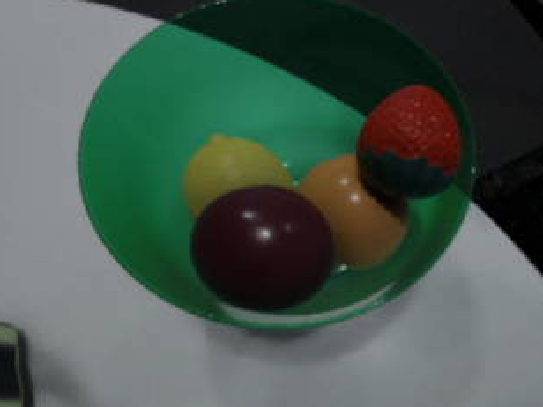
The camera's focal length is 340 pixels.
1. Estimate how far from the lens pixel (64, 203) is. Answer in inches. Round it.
10 inches.
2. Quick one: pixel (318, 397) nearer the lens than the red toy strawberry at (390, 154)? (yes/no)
No.
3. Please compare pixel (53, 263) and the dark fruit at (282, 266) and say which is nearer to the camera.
The dark fruit at (282, 266).
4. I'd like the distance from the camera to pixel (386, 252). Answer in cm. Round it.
16 centimeters.
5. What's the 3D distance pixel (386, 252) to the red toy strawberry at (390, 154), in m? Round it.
0.05 meters.
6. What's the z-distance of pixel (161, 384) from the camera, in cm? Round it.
19 centimeters.
